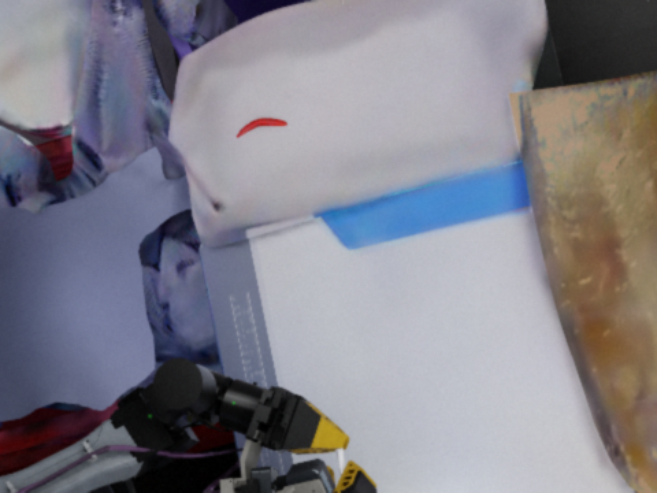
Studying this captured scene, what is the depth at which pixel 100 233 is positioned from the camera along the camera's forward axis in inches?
117.56

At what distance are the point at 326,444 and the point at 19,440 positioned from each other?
700mm

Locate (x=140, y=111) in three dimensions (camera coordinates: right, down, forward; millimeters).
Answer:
(-255, -183, 3040)

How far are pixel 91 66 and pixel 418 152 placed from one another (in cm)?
53.4

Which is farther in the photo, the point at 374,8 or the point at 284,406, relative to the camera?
the point at 374,8

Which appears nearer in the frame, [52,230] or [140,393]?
[140,393]

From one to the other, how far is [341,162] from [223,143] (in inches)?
6.58

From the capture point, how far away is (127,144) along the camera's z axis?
302.4 centimetres

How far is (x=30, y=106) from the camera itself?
10.178 ft

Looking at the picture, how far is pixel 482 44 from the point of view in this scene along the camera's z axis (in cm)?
284.0

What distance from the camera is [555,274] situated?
107.47 inches

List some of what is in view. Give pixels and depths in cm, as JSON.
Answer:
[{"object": "white lumpy block", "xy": [311, 63], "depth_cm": 289.7}]

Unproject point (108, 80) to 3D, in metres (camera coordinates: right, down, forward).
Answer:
(-0.302, -0.229, 3.077)

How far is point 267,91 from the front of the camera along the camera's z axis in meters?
2.912

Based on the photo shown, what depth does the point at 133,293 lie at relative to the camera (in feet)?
9.714

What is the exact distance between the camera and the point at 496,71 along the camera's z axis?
2817mm

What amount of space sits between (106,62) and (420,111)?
1.652ft

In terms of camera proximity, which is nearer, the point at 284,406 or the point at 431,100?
the point at 284,406
